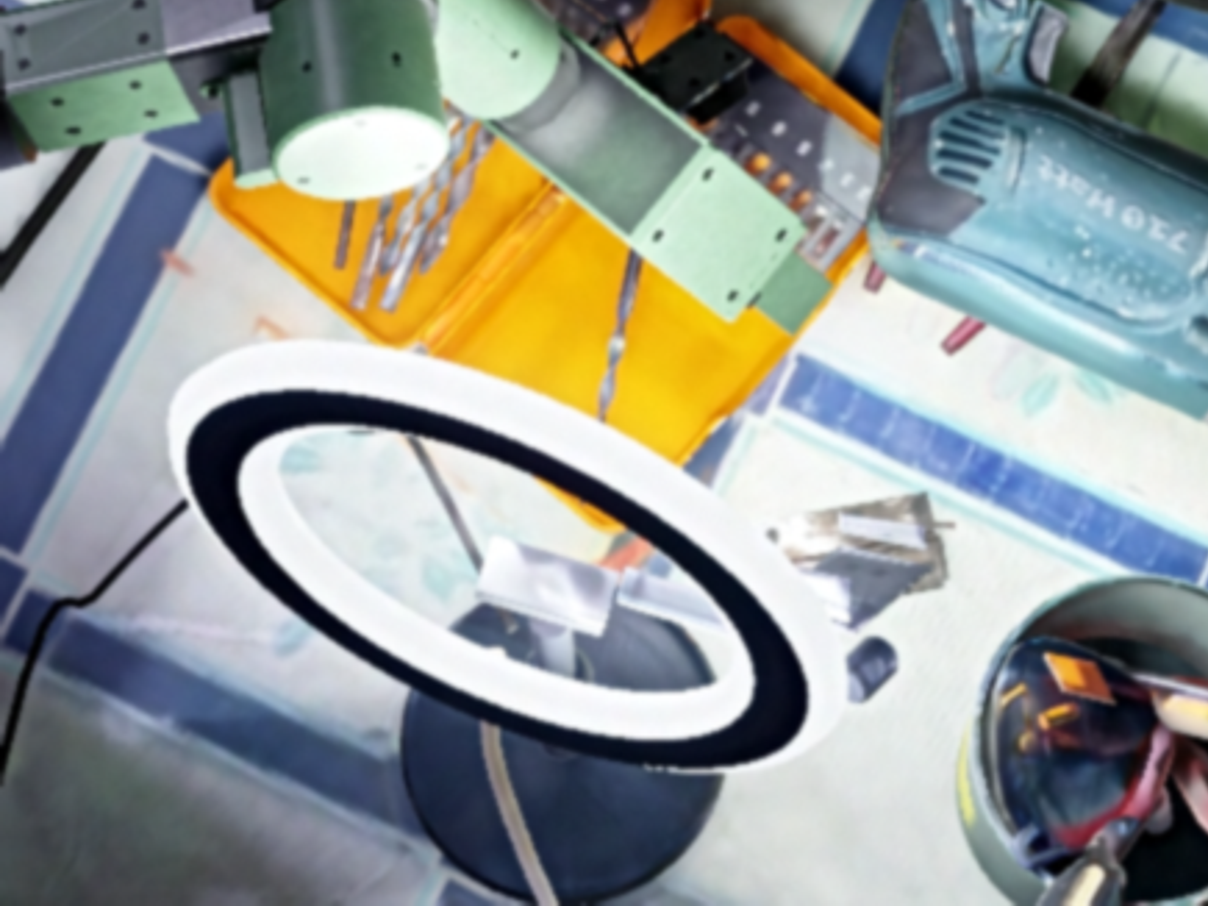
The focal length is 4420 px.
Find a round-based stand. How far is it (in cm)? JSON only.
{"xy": [606, 826], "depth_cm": 167.5}
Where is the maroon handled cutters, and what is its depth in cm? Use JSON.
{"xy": [1123, 51], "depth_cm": 176.1}
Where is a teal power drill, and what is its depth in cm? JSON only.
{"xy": [1073, 248], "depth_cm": 167.7}
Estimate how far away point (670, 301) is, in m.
1.74
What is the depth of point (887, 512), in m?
1.72
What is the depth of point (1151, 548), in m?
1.73
